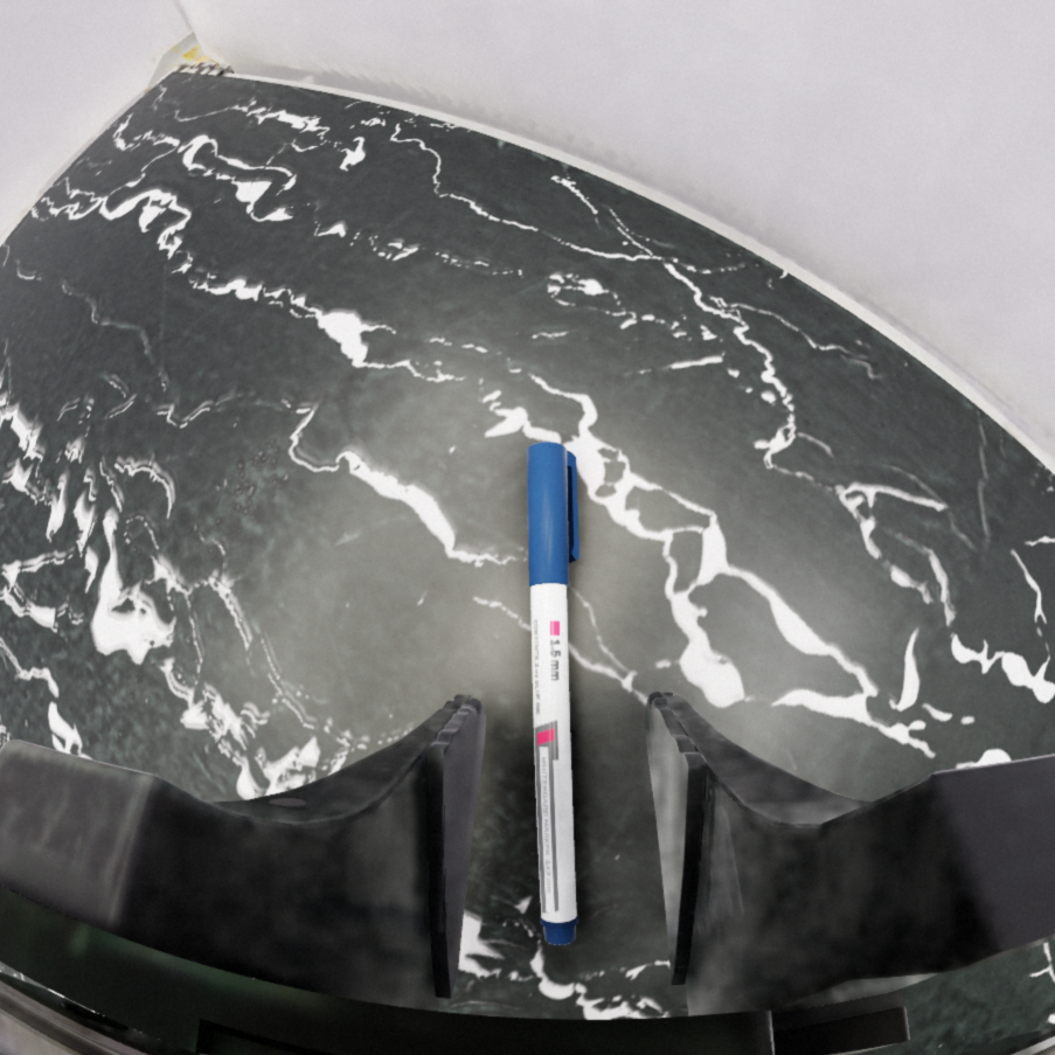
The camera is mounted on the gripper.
Taking its longest dimension, the blue marker cap near (555, 552) measures about 1.6 inches.
The image puts the blue marker cap near (555, 552) at a depth of 6.3 inches.
